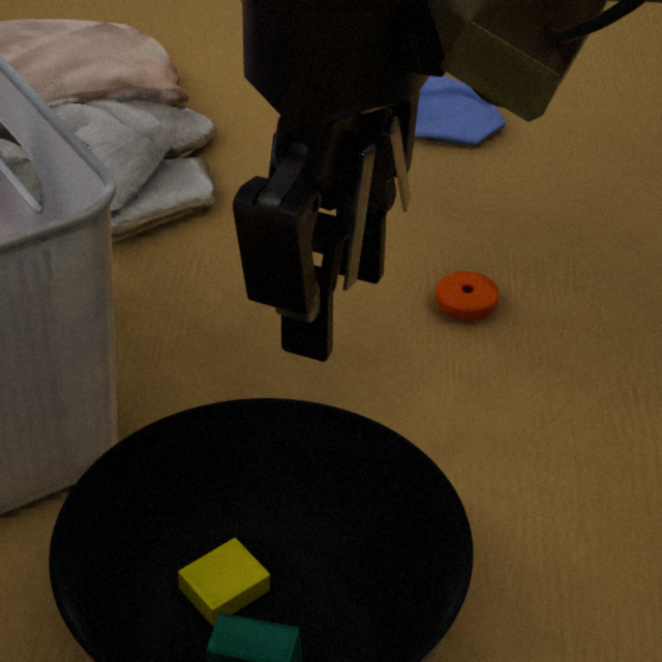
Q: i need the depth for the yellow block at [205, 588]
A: About 61.3 cm.
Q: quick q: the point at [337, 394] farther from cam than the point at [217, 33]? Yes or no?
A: No.
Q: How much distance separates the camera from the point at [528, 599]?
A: About 63.6 cm.
